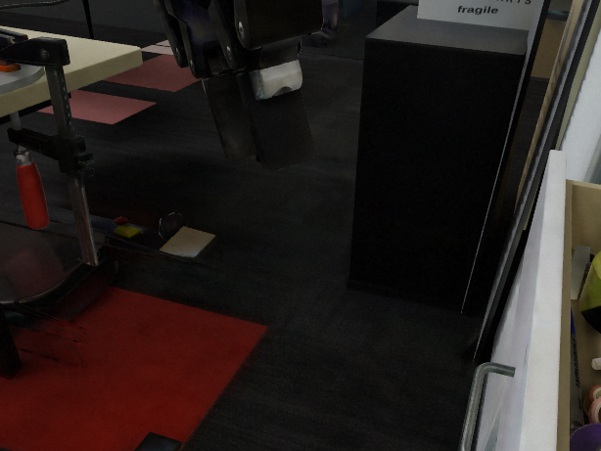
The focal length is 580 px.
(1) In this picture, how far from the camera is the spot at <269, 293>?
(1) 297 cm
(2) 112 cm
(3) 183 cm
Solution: 3
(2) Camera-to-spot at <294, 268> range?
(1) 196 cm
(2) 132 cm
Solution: 1
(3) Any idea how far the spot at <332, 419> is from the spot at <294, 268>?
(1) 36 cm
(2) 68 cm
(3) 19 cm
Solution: 2
